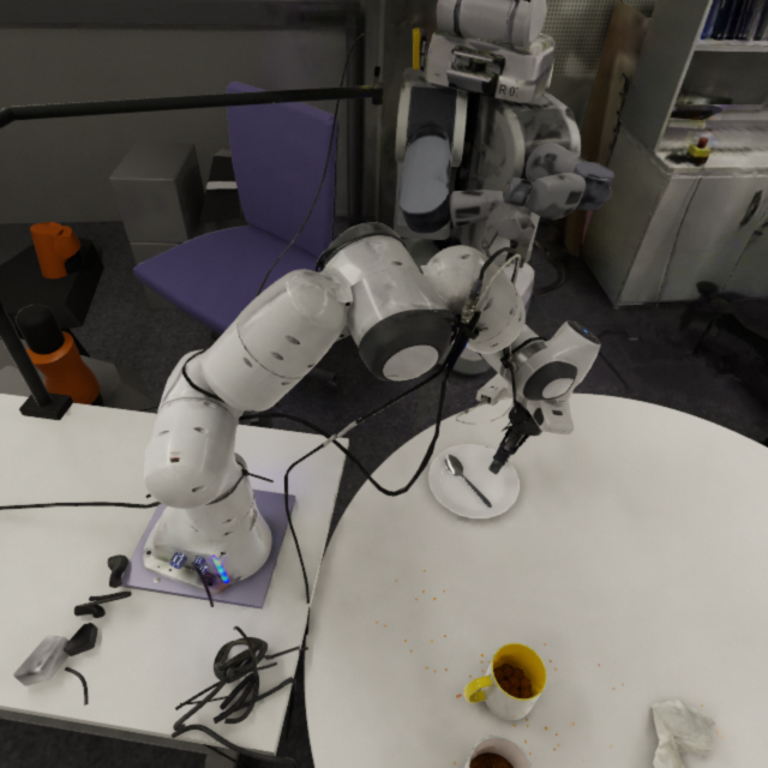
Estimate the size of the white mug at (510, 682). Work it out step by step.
Actual size ≈ 11.6 cm
Edges: (489, 707), (537, 653)
Size in the image = √((537 − 489)² + (707 − 653)²) = 72 px
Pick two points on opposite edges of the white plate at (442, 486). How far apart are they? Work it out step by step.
Actual size ≈ 19.1 cm
Edges: (428, 481), (519, 481)
Size in the image = 519 − 428 = 91 px
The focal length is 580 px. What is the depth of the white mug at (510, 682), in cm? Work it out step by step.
Depth = focal length × actual size ÷ size in the image = 580 × 11.6 ÷ 72 = 93.4 cm
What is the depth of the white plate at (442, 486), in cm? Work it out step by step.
Depth = focal length × actual size ÷ size in the image = 580 × 19.1 ÷ 91 = 121.7 cm
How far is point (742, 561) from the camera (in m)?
1.106
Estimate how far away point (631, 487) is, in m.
1.222
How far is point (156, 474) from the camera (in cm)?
70.9
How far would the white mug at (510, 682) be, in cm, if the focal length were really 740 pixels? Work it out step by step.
Depth = focal length × actual size ÷ size in the image = 740 × 11.6 ÷ 72 = 119.2 cm
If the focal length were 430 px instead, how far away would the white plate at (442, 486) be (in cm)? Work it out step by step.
Depth = focal length × actual size ÷ size in the image = 430 × 19.1 ÷ 91 = 90.3 cm
